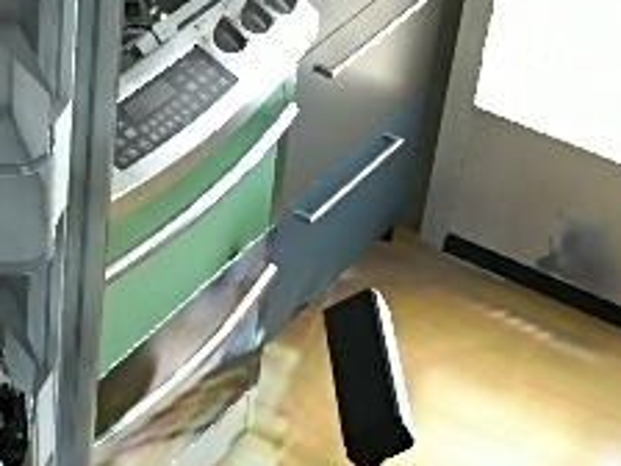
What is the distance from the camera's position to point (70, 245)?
1.598 metres

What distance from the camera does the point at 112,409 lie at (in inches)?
114.49

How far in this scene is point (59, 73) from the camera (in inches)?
56.97

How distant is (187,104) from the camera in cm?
270.6

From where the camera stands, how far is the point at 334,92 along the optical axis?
11.098 ft

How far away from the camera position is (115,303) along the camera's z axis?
2.778m

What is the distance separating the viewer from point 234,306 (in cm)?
316.7
